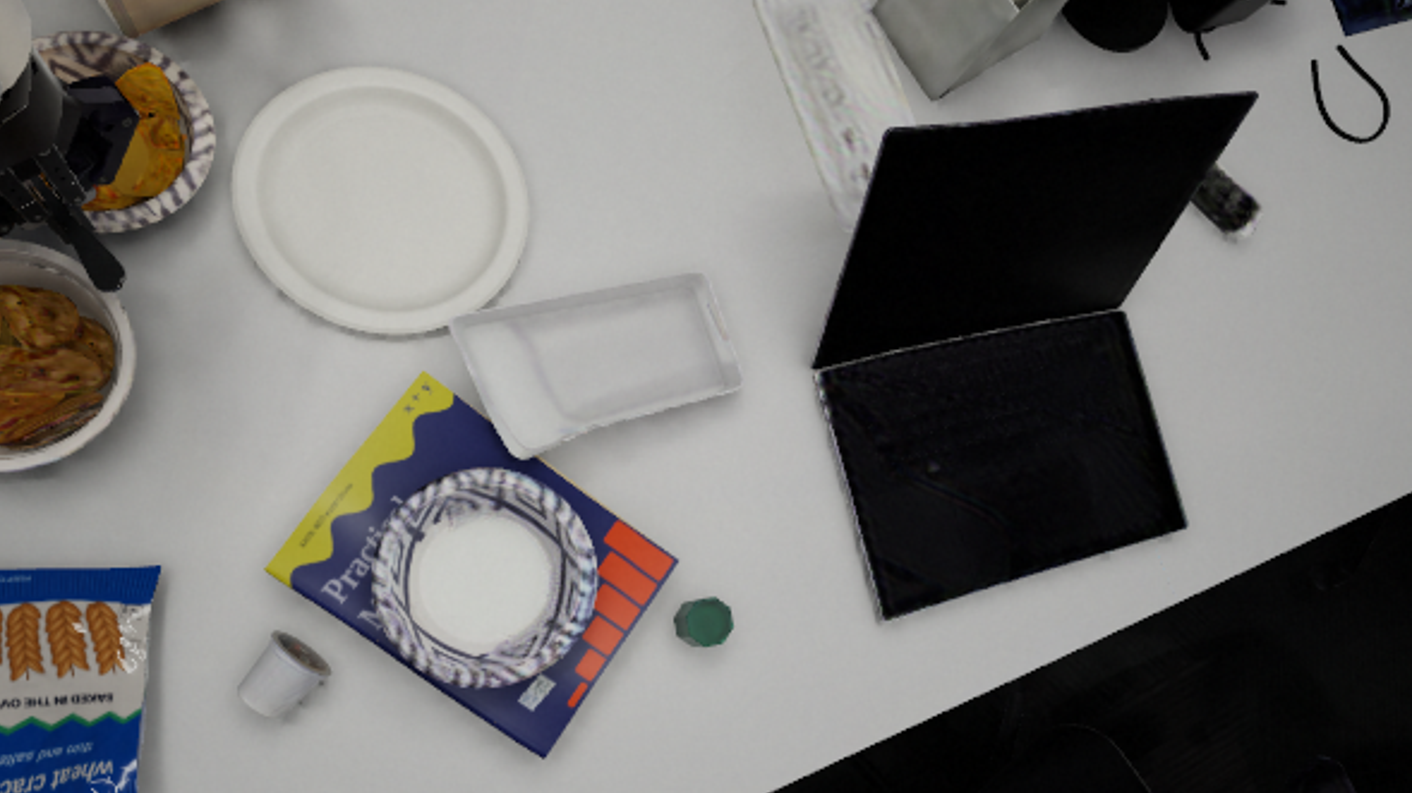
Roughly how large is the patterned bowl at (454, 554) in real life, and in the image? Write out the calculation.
True size ≈ 15.2 cm
Edge pixels: (372, 577), (596, 577)
Size in the image = 596 - 372 = 224 px
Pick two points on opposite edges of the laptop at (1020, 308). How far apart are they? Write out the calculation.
True size ≈ 39.4 cm
Edge pixels: (975, 591), (1053, 112)
Size in the image = sqrt((1053 - 975)^2 + (591 - 112)^2) = 485 px
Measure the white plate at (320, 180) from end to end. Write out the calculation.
True size ≈ 22.0 cm
Edge pixels: (233, 201), (526, 201)
Size in the image = 526 - 233 = 293 px
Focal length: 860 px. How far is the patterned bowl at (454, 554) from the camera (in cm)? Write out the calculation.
Depth = focal length * true size / size in the image = 860 * 15.2 / 224 = 58.4 cm
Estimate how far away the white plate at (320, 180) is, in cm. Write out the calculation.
Depth = focal length * true size / size in the image = 860 * 22.0 / 293 = 64.6 cm
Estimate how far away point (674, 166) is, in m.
0.77
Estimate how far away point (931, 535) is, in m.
0.78
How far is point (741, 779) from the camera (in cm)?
71.5
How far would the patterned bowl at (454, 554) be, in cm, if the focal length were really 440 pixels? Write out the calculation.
Depth = focal length * true size / size in the image = 440 * 15.2 / 224 = 29.9 cm
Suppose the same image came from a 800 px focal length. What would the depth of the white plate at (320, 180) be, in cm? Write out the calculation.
Depth = focal length * true size / size in the image = 800 * 22.0 / 293 = 60.1 cm
